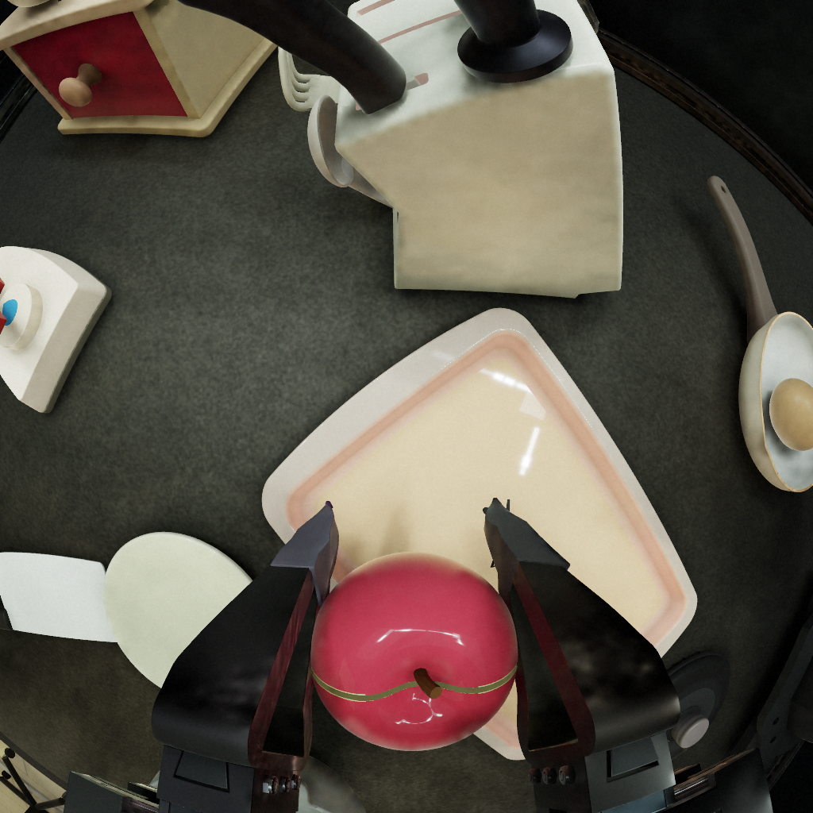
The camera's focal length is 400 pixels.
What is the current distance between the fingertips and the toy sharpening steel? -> 12.4 cm
